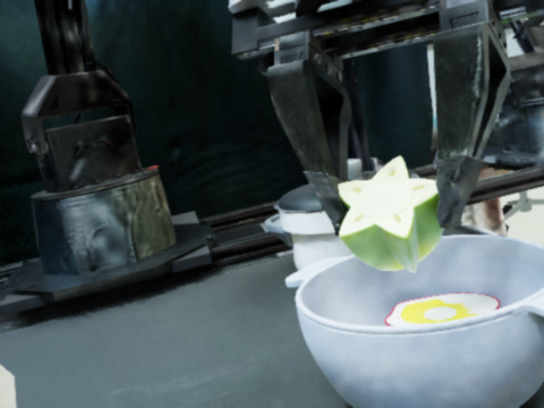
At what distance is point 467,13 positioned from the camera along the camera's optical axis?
0.231 meters

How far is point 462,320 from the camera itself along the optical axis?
21.0 centimetres

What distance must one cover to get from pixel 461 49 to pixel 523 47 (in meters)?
0.518

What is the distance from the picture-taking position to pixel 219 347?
1.235 feet

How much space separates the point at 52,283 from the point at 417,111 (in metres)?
0.552

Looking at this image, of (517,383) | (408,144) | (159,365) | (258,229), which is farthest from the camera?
(408,144)

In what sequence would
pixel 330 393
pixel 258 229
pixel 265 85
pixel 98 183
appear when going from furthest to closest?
1. pixel 265 85
2. pixel 258 229
3. pixel 98 183
4. pixel 330 393

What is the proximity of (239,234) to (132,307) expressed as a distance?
0.752 ft

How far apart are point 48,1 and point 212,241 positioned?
261mm

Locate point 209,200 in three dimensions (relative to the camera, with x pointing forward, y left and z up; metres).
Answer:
(0.816, 0.087, 0.005)

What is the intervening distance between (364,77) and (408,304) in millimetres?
532

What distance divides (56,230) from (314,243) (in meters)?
0.249

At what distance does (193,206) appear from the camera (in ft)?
2.697

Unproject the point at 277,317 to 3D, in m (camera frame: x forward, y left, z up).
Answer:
(0.406, -0.004, -0.079)

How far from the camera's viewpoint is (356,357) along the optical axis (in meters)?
0.228

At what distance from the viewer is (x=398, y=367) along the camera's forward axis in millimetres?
219

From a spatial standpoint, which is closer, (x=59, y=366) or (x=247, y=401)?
(x=247, y=401)

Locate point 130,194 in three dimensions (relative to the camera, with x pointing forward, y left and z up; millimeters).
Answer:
(546, 130, 9)

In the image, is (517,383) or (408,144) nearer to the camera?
(517,383)

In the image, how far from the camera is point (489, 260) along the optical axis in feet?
0.997

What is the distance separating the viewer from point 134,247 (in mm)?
544

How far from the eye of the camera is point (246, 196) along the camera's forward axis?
2.659ft

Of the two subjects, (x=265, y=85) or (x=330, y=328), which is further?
(x=265, y=85)
